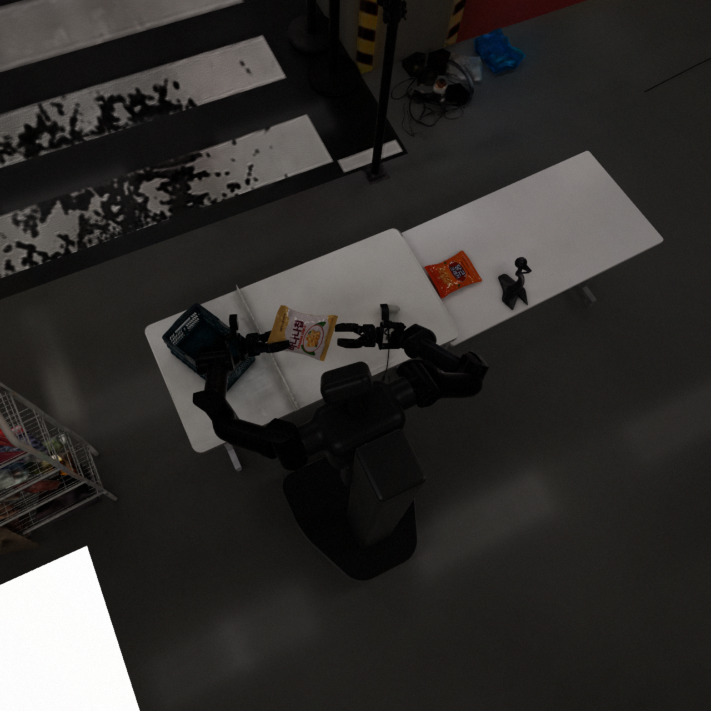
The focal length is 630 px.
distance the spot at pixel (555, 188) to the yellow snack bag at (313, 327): 1.53 m.
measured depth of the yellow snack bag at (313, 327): 2.31 m.
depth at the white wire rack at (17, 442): 2.14 m.
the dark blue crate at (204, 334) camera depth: 2.65 m.
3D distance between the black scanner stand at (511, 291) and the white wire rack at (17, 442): 2.03 m.
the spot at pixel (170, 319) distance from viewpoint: 2.67 m.
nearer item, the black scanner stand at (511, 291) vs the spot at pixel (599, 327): The black scanner stand at (511, 291).
